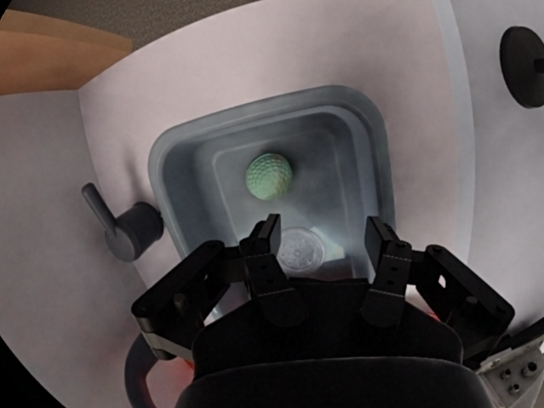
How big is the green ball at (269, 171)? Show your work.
Physical span ≈ 3.9 cm
Endpoints: (269, 153), (269, 200)
Span in pixels = 200 - 153 = 47 px
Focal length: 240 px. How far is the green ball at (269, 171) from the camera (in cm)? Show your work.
Depth = focal length · physical span / span in pixels = 240 · 3.9 / 47 = 19.9 cm
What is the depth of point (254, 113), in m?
0.149
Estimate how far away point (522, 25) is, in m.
0.125
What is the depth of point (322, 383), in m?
0.025
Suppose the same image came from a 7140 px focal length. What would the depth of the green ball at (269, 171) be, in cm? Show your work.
Depth = focal length · physical span / span in pixels = 7140 · 3.9 / 47 = 592.5 cm
